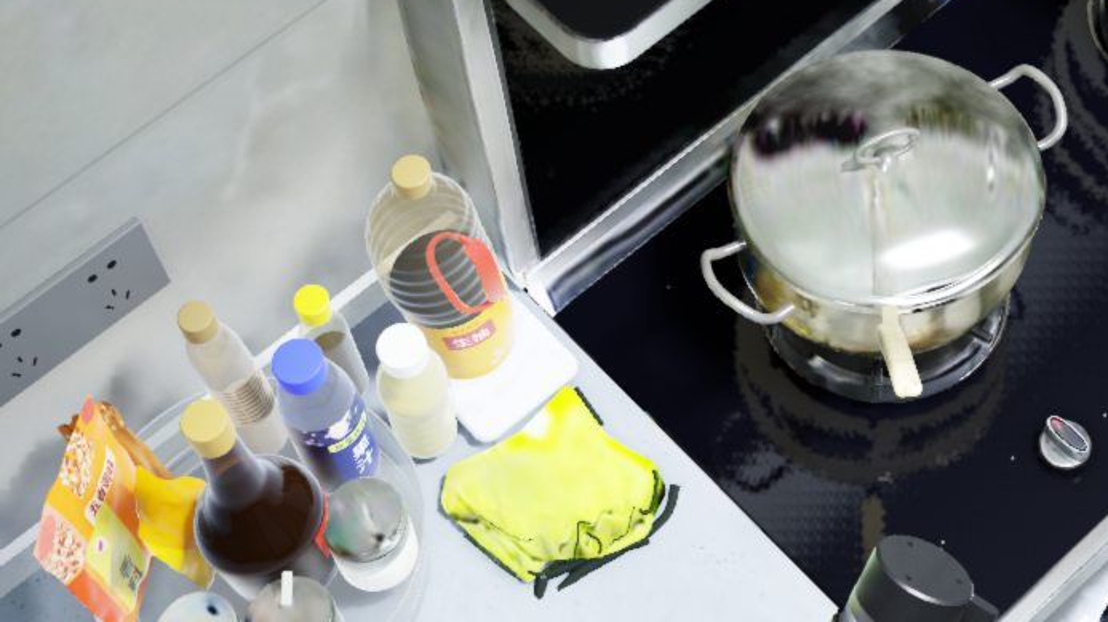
Let me know whether the pot lid at pixel (888, 205) exceeds 0.6m in width. Answer yes or no. Answer: No.
From the camera, how far is the orange seasoning packet at pixel (87, 514)? [m] Number only. Answer: 1.57
From where this photo was taken, how far away is the white rounded-square slab? [m] Number only. Answer: 1.76
From the camera, how far is the yellow-green oven gloves? [m] Number only. Answer: 1.70
